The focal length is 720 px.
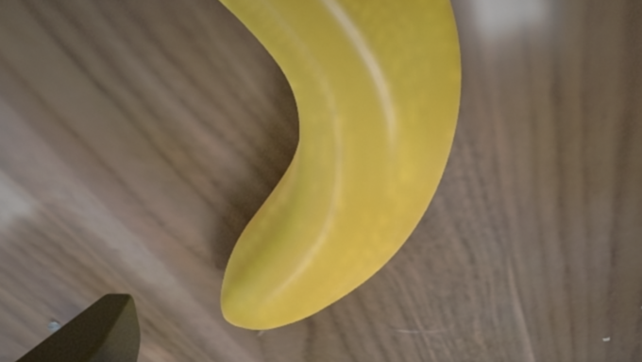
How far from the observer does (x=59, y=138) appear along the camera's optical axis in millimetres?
183

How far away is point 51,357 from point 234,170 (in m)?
0.108

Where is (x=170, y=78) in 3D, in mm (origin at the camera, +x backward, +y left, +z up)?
(-168, 35, 24)

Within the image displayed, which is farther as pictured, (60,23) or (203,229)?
(203,229)

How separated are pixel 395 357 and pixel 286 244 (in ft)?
0.436

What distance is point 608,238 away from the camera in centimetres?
22.5

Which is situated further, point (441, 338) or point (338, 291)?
point (441, 338)

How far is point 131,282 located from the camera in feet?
0.782

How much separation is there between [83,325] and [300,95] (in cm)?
5.8

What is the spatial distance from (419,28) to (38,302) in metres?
0.182

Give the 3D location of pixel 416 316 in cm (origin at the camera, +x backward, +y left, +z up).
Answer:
(-26.1, -3.5, -4.9)

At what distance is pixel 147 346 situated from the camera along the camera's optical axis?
27.5 cm

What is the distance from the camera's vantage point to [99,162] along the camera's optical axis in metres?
0.191

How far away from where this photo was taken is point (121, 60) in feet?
0.537

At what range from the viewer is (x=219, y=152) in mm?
189

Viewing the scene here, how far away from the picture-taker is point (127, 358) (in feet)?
0.352

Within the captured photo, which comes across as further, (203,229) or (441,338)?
(441,338)

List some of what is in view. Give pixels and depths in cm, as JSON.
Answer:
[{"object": "yellow banana", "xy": [363, 146], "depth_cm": 13.8}]
